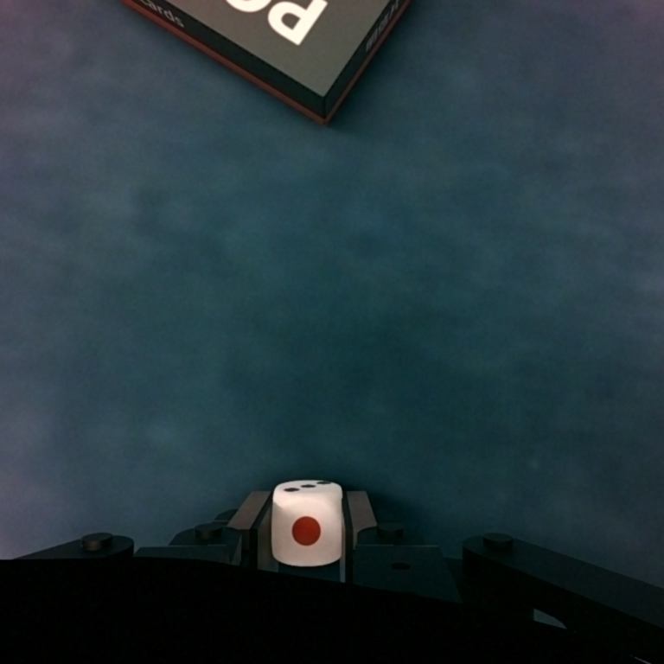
### The white die @ (307, 525) is how far from the camera?
A) 12.7 cm
B) 8.5 cm
A

### Compute the norm of the vector from the white die @ (307, 525) to pixel (73, 514).
A) 3.6 cm
B) 6.8 cm
B

### Depth reading at pixel (73, 514)?
A) 14.7 cm
B) 22.1 cm
C) 6.6 cm
D) 9.8 cm
A

### How far is pixel (560, 391) away from pixel (533, 185)?
A) 15.7 cm
B) 3.5 cm
C) 9.5 cm
D) 5.8 cm
D

### So how far away from us is pixel (560, 391) in this picture?
A) 9.8 cm
B) 22.5 cm
C) 14.8 cm
D) 34.0 cm
C

### From the camera, how far is pixel (577, 93)?
A) 32.4 cm
B) 15.4 cm
C) 7.3 cm
B

